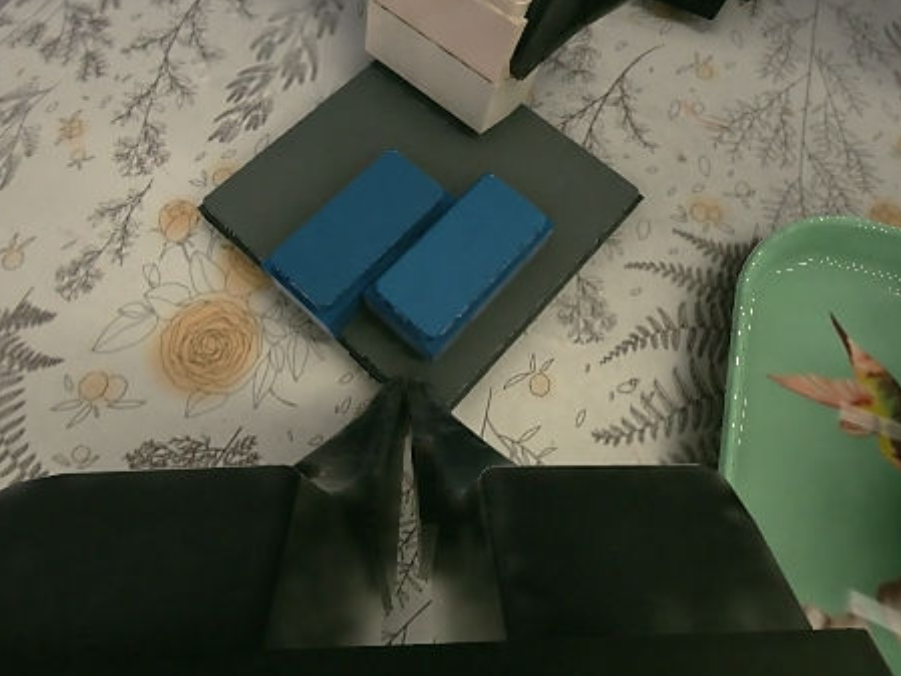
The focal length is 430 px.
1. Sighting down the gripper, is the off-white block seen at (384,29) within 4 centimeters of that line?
Nope
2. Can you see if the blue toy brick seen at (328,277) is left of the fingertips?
Yep
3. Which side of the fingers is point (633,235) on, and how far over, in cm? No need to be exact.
Just about 10 centimeters to the right.
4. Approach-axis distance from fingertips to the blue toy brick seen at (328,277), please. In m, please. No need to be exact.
Approximately 0.02 meters.
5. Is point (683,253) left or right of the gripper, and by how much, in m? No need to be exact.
Best guess: 0.12 meters to the right.
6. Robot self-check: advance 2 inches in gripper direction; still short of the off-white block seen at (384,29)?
Yep
